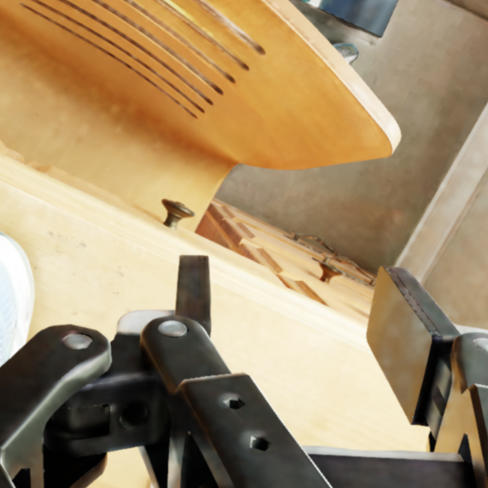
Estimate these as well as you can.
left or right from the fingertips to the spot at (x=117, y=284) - Left.
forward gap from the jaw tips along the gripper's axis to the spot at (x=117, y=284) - 27.8 cm.
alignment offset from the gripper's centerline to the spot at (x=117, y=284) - 6.7 cm left; 12.6 cm down.
